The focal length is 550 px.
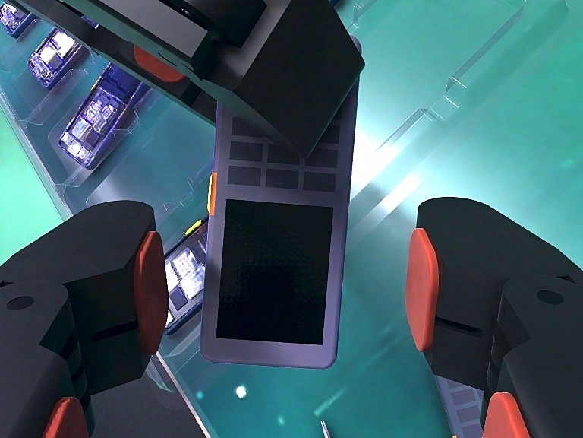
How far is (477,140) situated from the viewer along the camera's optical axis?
13.48 inches

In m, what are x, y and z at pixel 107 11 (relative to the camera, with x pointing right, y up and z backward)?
(-0.045, 0.050, -0.133)

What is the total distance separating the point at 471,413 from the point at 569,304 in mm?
190

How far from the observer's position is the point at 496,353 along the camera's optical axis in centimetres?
13.5

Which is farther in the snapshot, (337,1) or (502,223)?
(337,1)

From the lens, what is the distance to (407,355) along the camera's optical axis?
12.81 inches

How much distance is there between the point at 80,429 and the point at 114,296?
44 mm

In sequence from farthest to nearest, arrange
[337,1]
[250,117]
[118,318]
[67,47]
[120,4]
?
[67,47], [337,1], [250,117], [118,318], [120,4]

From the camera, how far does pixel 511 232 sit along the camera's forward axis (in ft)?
0.536

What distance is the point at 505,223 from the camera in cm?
16.9

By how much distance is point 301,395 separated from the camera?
1.136ft

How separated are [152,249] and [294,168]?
64mm

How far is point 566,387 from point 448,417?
8.41 inches

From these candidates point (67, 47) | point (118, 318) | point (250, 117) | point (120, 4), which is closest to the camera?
point (120, 4)

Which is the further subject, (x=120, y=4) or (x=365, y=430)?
(x=365, y=430)

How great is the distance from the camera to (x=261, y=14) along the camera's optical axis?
0.494 feet

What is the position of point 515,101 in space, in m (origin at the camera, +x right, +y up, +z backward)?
(0.139, 0.073, -0.339)

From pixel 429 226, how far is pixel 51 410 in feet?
0.374

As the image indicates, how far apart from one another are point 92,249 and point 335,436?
229mm

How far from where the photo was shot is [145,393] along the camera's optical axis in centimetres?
88.0

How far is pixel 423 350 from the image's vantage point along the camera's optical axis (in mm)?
164

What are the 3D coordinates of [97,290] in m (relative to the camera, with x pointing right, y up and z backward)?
(-0.051, -0.019, -0.145)

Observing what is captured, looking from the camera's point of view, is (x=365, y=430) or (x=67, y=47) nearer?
(x=365, y=430)
